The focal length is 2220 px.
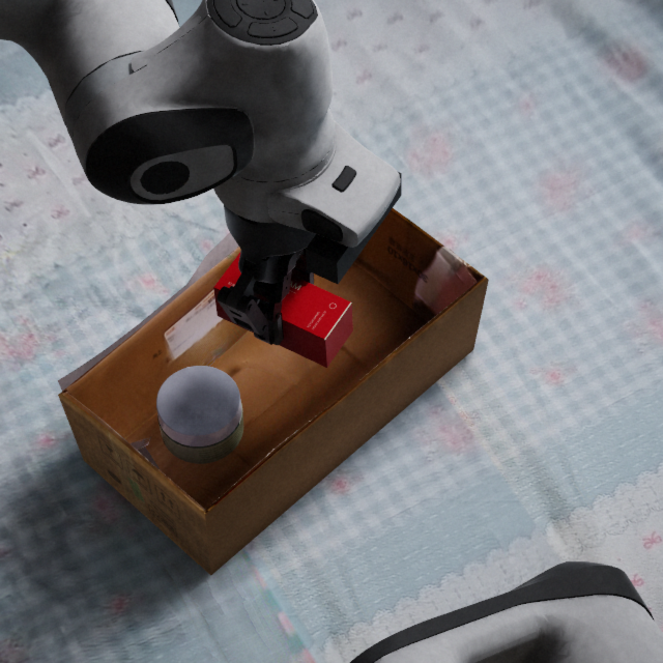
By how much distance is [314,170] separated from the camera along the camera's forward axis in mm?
1504

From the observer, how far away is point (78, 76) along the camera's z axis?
1440 millimetres

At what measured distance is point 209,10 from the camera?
140.9 cm

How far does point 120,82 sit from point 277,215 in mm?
162

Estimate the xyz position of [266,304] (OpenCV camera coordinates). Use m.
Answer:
(-0.048, -0.020, 1.648)

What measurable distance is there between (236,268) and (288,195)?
20.1 cm

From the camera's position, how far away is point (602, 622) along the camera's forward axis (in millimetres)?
1248

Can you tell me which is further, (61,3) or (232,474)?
(232,474)

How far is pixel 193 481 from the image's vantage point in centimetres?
175.8

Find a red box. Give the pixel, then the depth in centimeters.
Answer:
[307,320], 166.4 centimeters

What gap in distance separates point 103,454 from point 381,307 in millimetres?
276

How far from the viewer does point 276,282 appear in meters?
1.62

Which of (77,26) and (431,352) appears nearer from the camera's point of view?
(77,26)

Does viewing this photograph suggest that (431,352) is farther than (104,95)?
Yes

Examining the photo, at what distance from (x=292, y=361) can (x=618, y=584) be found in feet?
1.95

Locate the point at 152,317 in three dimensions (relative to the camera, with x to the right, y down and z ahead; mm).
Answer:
(-141, -11, 1754)

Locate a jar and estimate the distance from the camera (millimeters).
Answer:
(228, 444), 1757 millimeters

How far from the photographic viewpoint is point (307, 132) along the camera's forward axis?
4.817 ft

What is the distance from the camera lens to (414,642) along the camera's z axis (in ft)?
3.79
